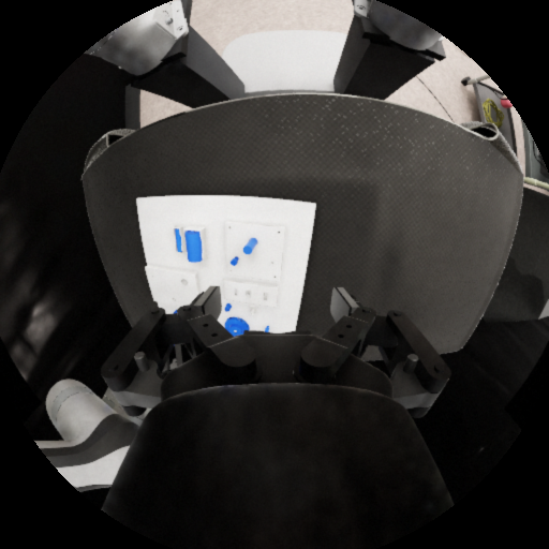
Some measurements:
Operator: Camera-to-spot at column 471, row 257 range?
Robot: 309 millimeters.
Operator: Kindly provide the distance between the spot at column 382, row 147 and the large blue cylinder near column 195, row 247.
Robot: 381 millimeters.
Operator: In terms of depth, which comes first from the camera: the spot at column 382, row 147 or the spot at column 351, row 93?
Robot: The spot at column 382, row 147.
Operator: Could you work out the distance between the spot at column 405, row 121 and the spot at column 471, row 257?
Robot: 335 millimeters.
